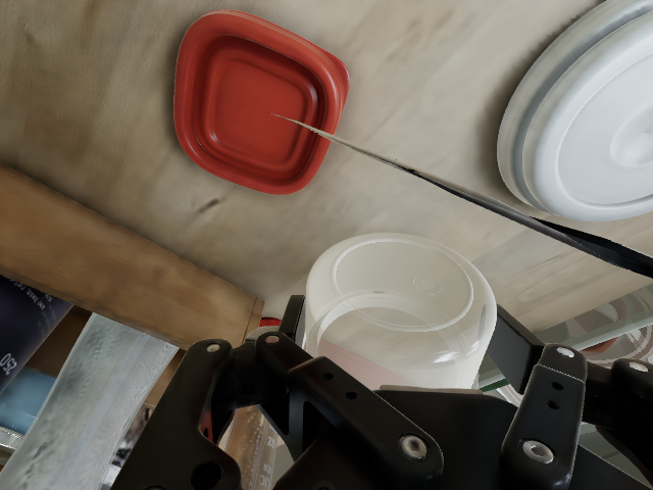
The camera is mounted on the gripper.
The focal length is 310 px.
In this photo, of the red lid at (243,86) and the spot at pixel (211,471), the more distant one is the red lid at (243,86).
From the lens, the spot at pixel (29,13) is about 5 in away.
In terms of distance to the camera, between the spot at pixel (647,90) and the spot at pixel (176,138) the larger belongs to the spot at pixel (176,138).
